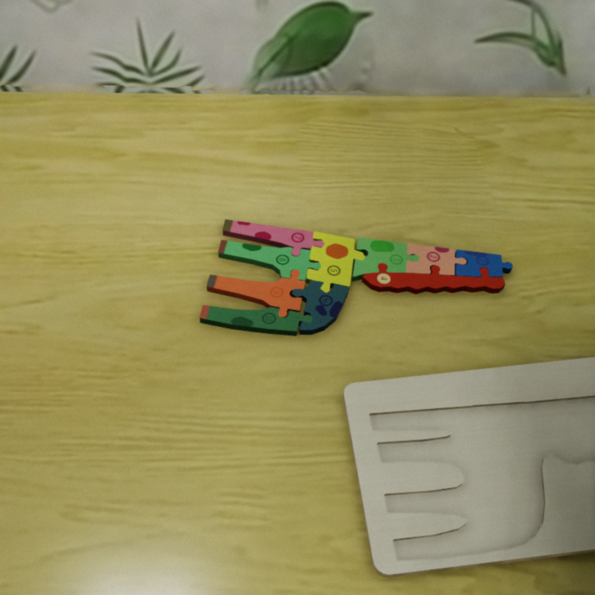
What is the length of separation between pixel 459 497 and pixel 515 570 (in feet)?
0.17

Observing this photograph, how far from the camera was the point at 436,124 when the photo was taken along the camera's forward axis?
2.384 ft

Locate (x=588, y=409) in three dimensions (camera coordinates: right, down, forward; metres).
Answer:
(0.201, 0.078, 0.544)

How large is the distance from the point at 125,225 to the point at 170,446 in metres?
0.20

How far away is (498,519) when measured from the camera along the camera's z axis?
49.2cm

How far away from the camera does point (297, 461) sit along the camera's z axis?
0.51 meters

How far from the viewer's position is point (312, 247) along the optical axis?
0.62 metres

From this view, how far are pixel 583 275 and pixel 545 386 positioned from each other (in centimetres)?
12.0

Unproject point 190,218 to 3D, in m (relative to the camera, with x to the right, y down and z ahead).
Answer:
(-0.087, -0.065, 0.640)

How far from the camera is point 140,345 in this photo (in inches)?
22.14

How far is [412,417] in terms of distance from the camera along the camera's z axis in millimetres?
534

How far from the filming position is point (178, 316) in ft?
1.90

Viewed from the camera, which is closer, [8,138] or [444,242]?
[444,242]

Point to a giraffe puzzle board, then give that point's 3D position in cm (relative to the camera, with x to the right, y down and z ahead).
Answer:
(420, 456), at (8.1, 10.5, 51.6)

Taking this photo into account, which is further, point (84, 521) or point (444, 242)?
point (444, 242)

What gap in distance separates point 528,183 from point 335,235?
0.19 metres

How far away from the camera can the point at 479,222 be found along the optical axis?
65.2cm
